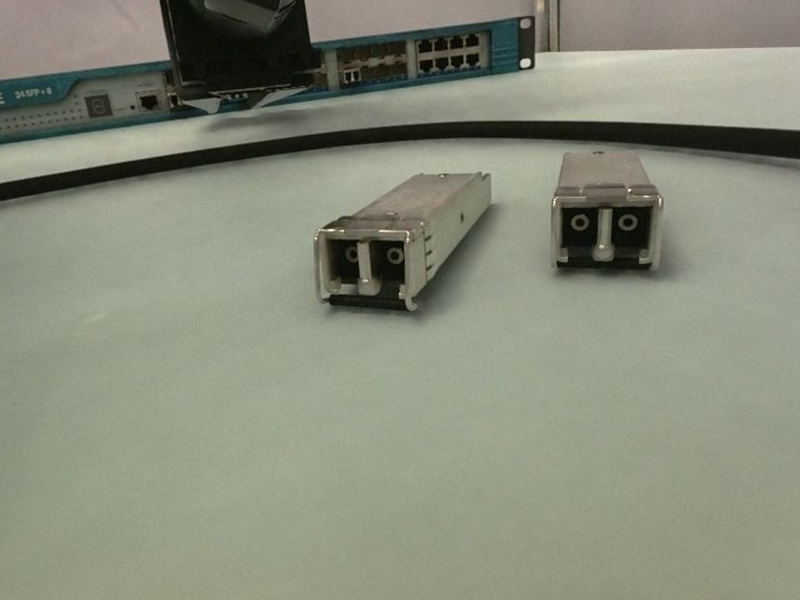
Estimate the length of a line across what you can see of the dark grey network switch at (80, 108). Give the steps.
True span ≈ 4.3 cm
Edge pixels: (76, 70), (84, 133)
Span in pixels = √((84 − 76)² + (133 − 70)²) = 64 px
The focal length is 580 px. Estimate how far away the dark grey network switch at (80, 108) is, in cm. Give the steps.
Distance = focal length × true span ÷ span in pixels = 580 × 4.3 ÷ 64 = 39.0 cm
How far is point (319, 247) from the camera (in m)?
0.080
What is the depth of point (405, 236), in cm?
7.5
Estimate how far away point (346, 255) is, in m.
0.084
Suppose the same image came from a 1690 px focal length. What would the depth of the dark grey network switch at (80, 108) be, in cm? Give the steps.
Distance = focal length × true span ÷ span in pixels = 1690 × 4.3 ÷ 64 = 113.5 cm
